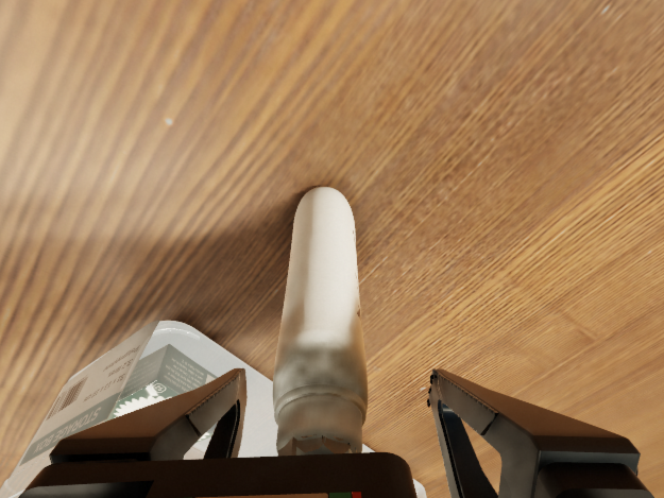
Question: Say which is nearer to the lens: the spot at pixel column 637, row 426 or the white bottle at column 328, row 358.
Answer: The white bottle at column 328, row 358 is closest.

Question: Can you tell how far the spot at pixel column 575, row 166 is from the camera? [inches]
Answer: Somewhere near 7.7 inches.

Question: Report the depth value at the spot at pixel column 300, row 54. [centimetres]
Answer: Approximately 16.7 centimetres.

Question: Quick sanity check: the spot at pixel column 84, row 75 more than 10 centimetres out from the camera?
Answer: yes

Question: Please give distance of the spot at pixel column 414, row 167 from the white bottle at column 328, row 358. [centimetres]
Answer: Just about 10.4 centimetres.

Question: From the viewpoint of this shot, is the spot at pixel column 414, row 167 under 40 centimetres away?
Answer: yes

